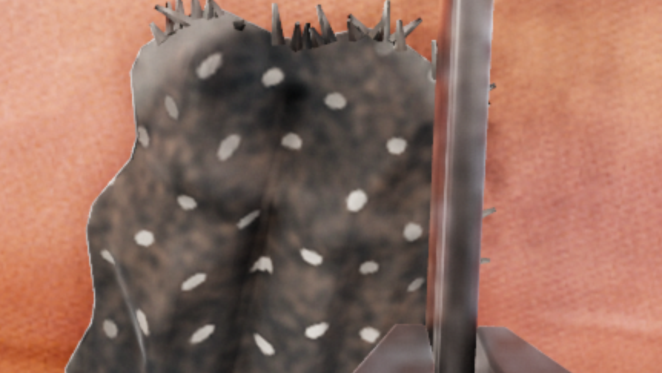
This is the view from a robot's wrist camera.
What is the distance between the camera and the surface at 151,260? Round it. Maybe 0.15 meters.
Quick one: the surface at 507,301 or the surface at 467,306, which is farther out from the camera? the surface at 507,301
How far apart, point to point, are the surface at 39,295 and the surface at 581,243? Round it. Straight line: 0.10 meters.
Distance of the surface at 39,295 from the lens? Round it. Estimated at 0.17 meters.
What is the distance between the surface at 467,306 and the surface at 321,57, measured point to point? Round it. It comes to 0.06 meters.
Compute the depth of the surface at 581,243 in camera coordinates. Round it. Looks like 0.16 meters.
